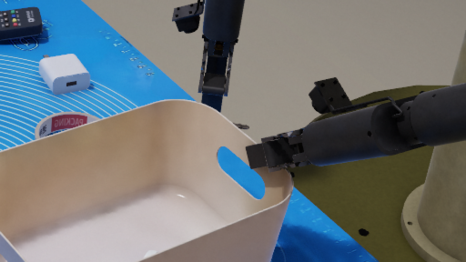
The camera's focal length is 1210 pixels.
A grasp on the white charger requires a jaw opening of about 0.06m.
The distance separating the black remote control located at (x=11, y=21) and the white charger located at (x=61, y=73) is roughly 0.13m.
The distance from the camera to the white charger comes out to 1.44m.
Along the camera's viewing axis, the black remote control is 1.52m out.
